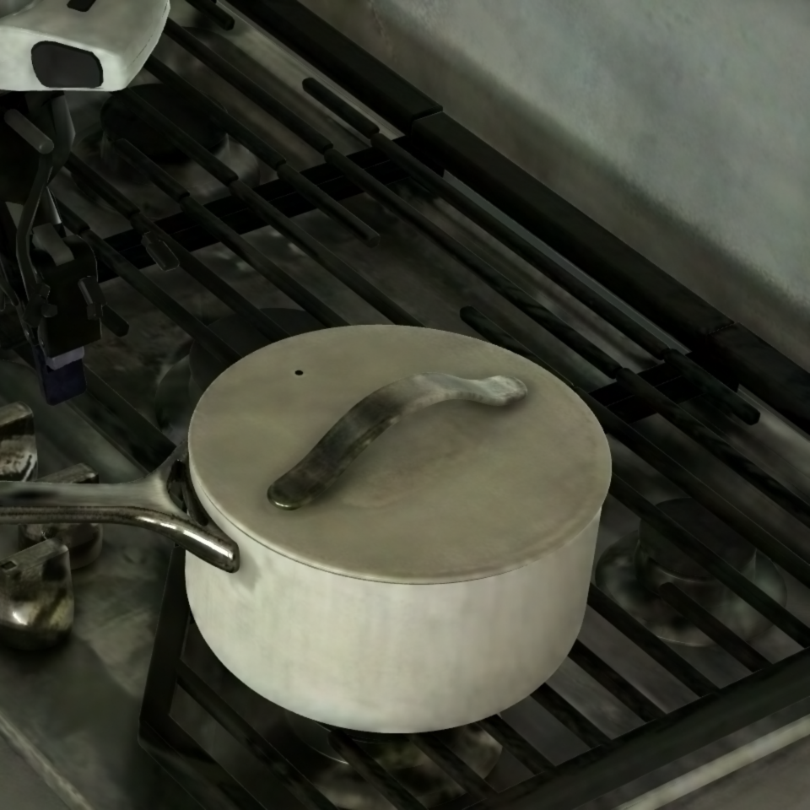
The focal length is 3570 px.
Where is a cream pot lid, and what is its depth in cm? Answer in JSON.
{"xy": [437, 454], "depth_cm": 170.4}
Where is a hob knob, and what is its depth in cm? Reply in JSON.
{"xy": [38, 584], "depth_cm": 180.2}
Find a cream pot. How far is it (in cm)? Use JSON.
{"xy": [348, 634], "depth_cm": 165.5}
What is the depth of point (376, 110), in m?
2.210
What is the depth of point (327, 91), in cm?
219.8
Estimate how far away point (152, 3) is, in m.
1.575
